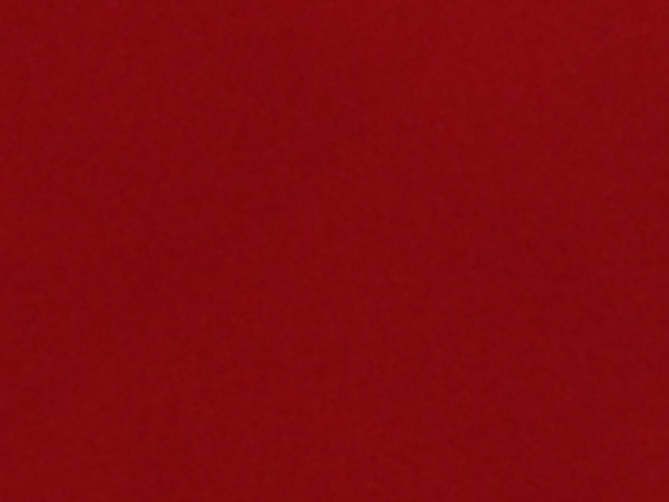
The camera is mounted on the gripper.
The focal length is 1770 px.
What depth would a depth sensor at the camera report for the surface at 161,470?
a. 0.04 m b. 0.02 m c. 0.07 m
c
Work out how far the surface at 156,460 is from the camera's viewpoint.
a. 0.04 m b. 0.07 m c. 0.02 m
b
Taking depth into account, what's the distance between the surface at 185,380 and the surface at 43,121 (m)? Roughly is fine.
0.01 m
